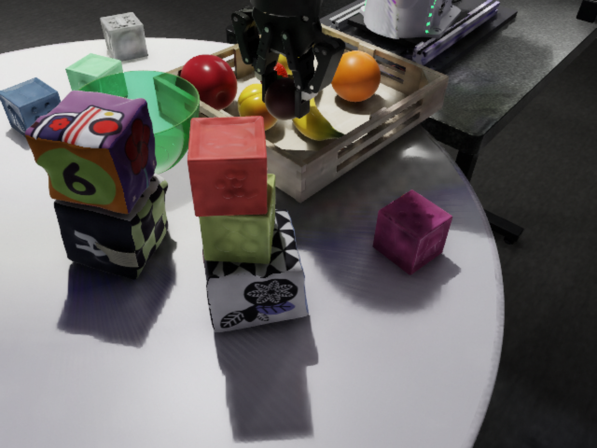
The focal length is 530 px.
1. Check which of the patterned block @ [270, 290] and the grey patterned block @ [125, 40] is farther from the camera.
The grey patterned block
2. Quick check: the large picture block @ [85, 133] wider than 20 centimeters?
No
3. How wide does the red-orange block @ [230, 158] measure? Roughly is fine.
5 centimeters
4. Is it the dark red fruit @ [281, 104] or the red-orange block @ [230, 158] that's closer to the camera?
The red-orange block
